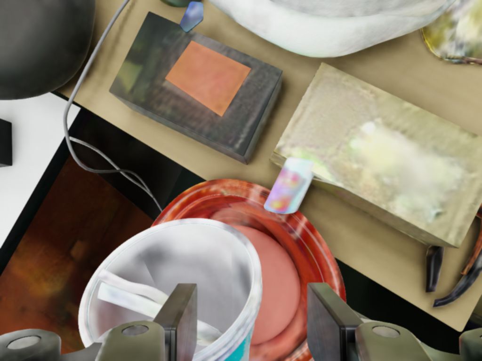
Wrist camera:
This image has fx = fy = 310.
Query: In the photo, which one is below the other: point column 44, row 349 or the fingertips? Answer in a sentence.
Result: Point column 44, row 349 appears below the fingertips in the photo.
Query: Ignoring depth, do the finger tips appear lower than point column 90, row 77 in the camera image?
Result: Yes.
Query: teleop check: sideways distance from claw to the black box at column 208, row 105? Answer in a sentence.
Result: The left/right gap between the gripper fingers and the black box at column 208, row 105 measures 0.031 m left.
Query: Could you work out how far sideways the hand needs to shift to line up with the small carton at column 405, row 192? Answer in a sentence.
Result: For the fingers to line up with the small carton at column 405, row 192, the hand should shift 0.125 m right.
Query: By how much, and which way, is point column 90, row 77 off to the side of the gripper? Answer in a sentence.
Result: In the left-right direction, point column 90, row 77 is displaced from the claw by 0.161 m left.
